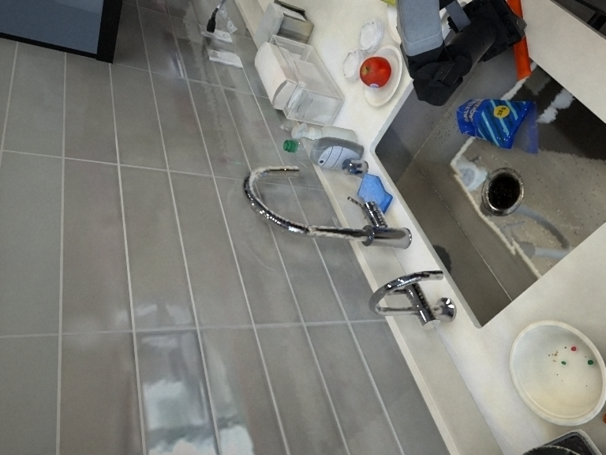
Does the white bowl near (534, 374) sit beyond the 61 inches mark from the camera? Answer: nope
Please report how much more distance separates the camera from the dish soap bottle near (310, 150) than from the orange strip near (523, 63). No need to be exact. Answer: 13 inches
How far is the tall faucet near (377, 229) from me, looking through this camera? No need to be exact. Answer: 41 inches
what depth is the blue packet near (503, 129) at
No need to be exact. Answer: 41 inches
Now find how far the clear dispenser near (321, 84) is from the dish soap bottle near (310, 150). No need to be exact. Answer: 11 inches
